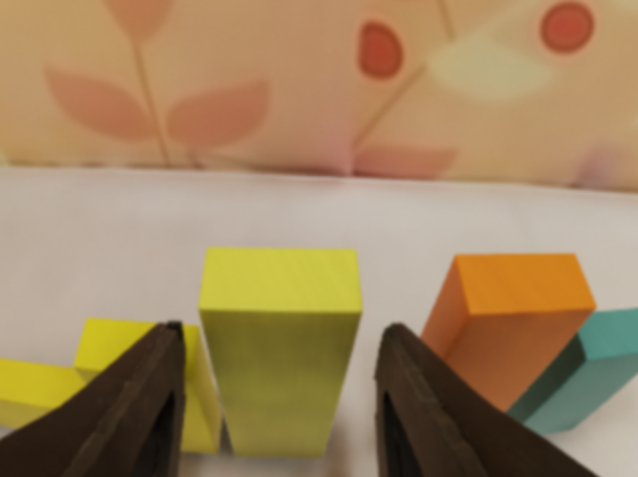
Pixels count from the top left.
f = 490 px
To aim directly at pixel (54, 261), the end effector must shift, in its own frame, down.
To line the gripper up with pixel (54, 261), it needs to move 10.1 centimeters left.
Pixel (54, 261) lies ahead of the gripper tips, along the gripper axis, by 9.0 centimeters.
